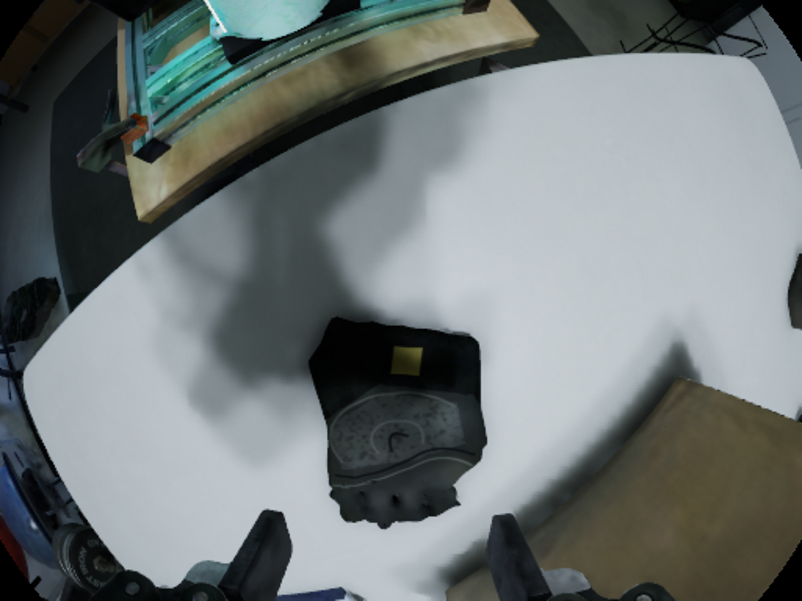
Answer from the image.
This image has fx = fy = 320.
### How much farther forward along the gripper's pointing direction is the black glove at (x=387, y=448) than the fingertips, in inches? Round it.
Still 4 inches.

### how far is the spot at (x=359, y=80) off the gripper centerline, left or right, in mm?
For the spot at (x=359, y=80): 45 millimetres left.

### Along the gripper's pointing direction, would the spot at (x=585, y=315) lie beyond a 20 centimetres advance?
No

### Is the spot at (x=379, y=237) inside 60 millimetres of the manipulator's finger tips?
No

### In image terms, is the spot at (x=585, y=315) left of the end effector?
No

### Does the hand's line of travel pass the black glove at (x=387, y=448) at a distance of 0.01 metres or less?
No

